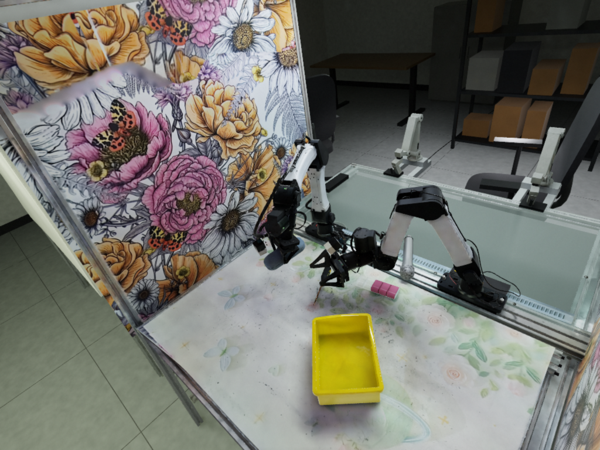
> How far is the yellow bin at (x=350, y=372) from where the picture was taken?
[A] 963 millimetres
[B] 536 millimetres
A
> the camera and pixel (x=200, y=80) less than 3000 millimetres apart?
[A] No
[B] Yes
B
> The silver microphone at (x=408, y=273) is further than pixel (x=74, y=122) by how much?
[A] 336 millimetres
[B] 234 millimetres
B
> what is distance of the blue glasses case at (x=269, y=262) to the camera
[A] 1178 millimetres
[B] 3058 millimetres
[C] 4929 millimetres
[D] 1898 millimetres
A
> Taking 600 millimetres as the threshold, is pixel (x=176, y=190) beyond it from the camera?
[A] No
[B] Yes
B
